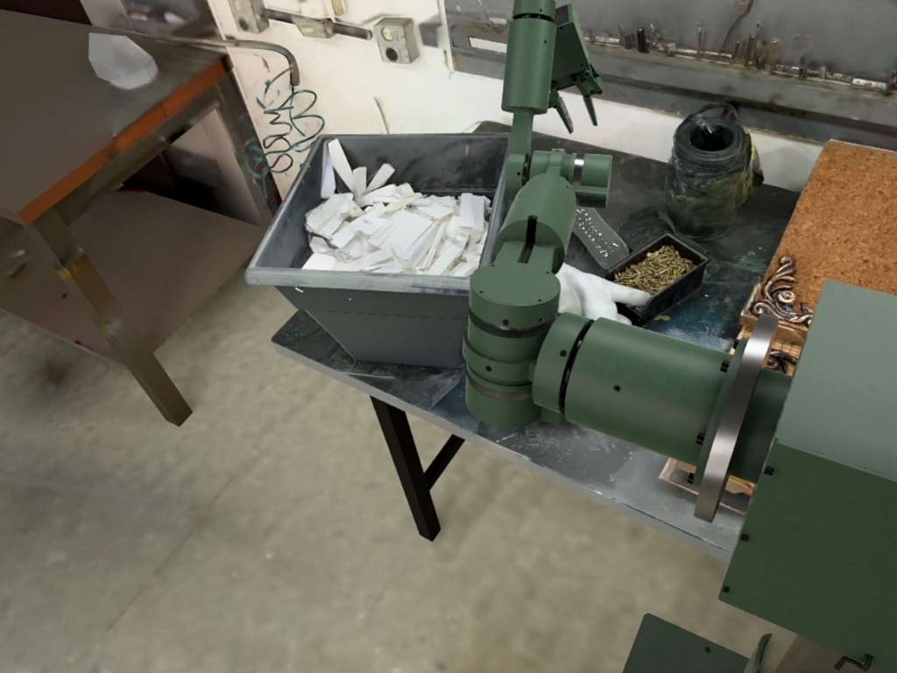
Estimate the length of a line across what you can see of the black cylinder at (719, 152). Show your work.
Physical size ≈ 25.3 cm
Endpoints: (704, 238), (728, 103)
Apparent size = √((728 − 704)² + (238 − 103)²) = 137 px
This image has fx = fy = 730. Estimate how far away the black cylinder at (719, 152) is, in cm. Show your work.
Distance from the camera = focal length × physical size ÷ apparent size = 730 × 25.3 ÷ 137 = 134.8 cm
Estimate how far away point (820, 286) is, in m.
1.230
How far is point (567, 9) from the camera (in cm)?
105.2
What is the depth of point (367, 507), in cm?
227.9
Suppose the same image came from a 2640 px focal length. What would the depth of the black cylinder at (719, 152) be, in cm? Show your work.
Distance from the camera = focal length × physical size ÷ apparent size = 2640 × 25.3 ÷ 137 = 487.5 cm
